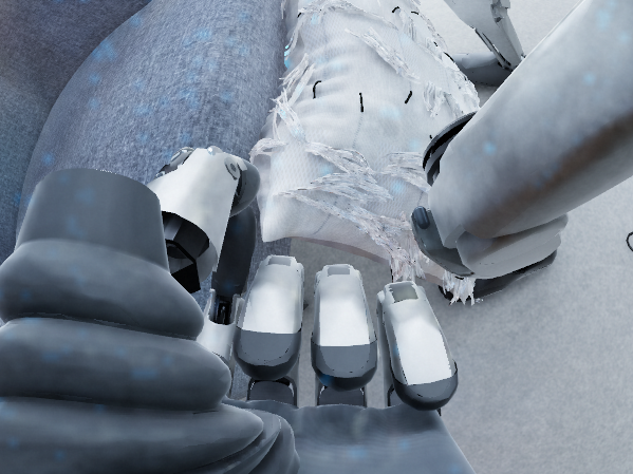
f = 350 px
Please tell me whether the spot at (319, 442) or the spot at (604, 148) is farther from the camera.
spot at (604, 148)

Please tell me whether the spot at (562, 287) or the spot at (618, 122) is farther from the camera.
spot at (562, 287)

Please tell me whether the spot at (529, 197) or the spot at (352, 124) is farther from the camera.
spot at (352, 124)

